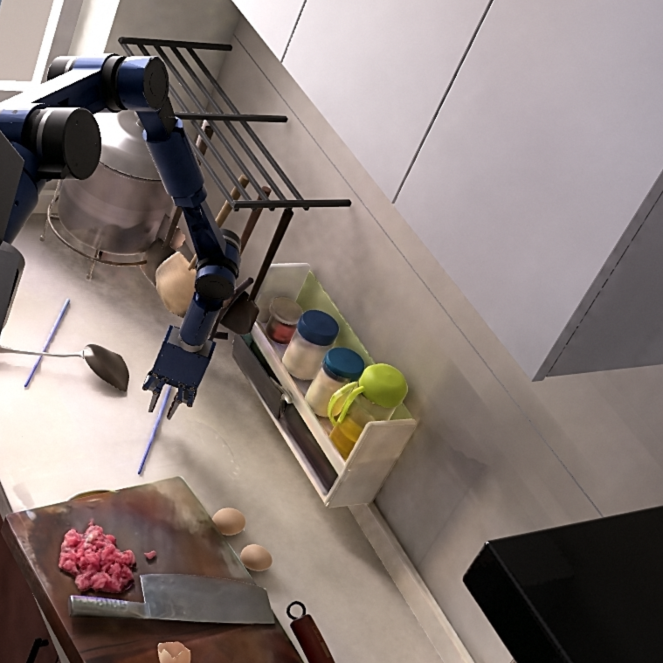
Could you estimate how far the utensil rack seen at [293, 203] is from the camera?
A. 1.13 metres
B. 0.58 metres
C. 2.20 metres
D. 4.27 metres
Answer:
C. 2.20 metres
If I'm looking through this camera, how far away is the steel cleaver seen at [203, 601]?
A. 3.80 metres
B. 1.97 metres
C. 7.32 metres
Answer:
B. 1.97 metres
In this picture, how far from the camera is the wire pot stand seen at [60, 238]?
A. 2.48 metres
B. 4.04 metres
Answer:
A. 2.48 metres
Estimate how far from the lens the point at [415, 177] is.
A. 1.58 metres
B. 2.29 metres
Answer:
A. 1.58 metres
If I'm looking through this camera, how far away is the black wok seen at [314, 655]?
A. 8.68 metres
B. 5.10 metres
C. 1.76 metres
D. 2.99 metres
Answer:
C. 1.76 metres
From where this photo was taken, how far away is the point at [521, 203]?
A. 1.43 metres
B. 2.38 metres
Answer:
A. 1.43 metres
